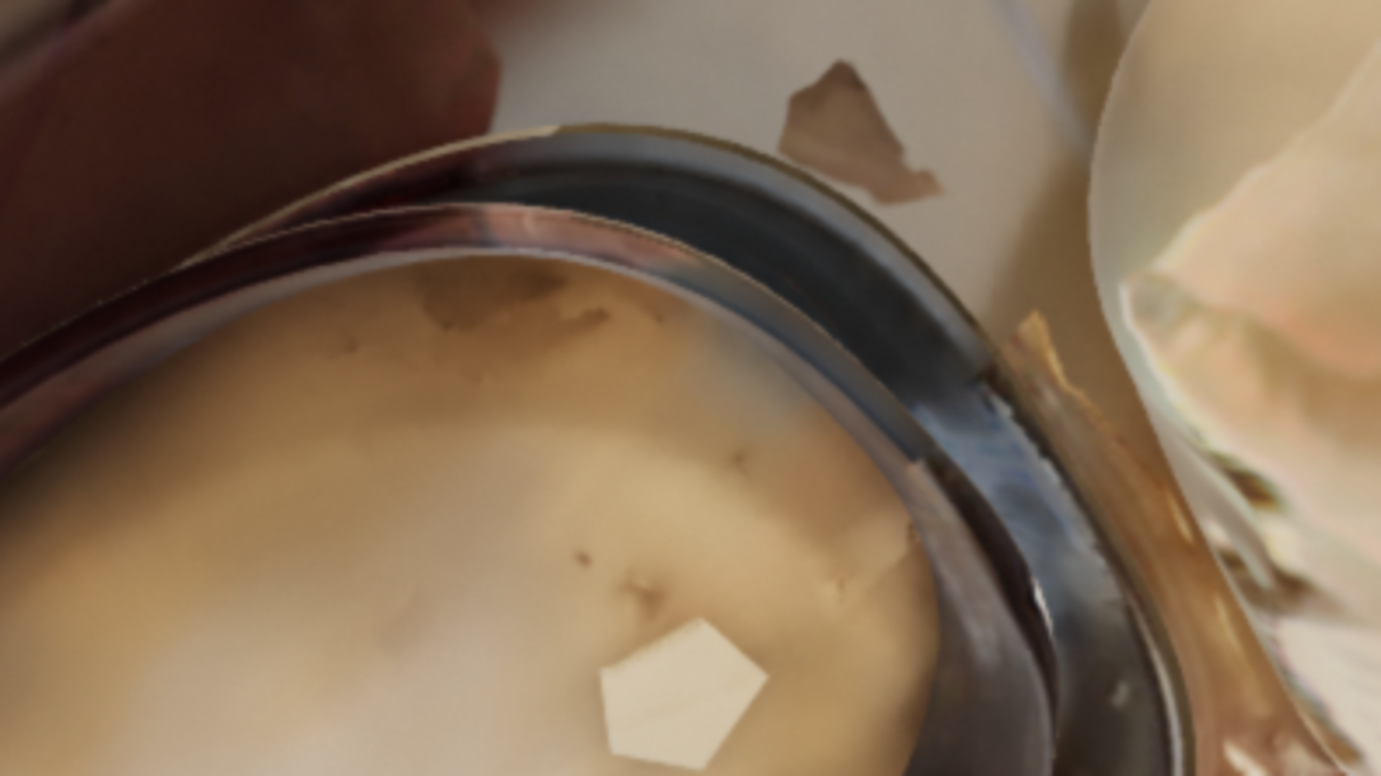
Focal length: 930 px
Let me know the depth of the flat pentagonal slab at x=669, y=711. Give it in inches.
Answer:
Around 8.8in
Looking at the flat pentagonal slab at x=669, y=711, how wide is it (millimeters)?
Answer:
Around 33mm
